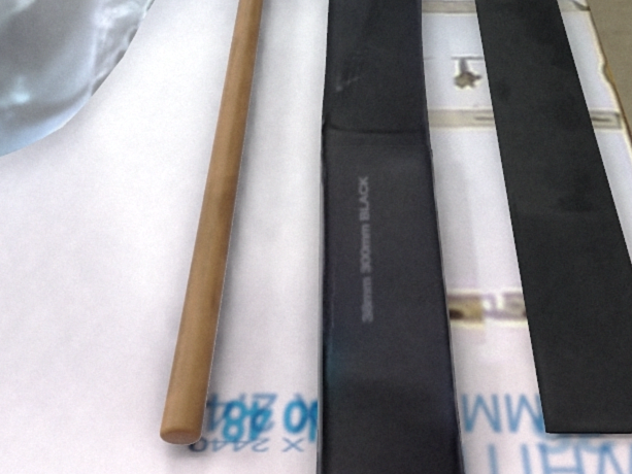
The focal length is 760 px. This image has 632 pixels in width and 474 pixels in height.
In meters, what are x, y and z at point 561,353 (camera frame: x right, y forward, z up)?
(0.073, 0.222, -0.035)

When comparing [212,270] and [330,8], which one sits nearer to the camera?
[212,270]

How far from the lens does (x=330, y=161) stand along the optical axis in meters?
0.265

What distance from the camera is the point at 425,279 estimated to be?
232 mm

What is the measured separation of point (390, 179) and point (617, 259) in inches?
3.10

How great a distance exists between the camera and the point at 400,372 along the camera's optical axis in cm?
21.4

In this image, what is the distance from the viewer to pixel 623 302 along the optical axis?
231 mm

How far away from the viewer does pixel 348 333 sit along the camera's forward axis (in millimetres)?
221

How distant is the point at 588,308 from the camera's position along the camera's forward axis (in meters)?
0.231

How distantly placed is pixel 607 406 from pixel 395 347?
0.062 m

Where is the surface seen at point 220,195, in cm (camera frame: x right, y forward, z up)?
(-3.2, 25.5, 1.4)

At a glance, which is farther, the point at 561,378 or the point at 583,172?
the point at 583,172

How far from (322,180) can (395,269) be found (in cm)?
4.5

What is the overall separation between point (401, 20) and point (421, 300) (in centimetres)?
14.6

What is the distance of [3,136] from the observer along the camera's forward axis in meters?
0.263

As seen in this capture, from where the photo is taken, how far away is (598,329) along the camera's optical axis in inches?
8.90

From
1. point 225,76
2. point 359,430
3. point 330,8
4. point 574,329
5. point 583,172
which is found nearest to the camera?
point 359,430
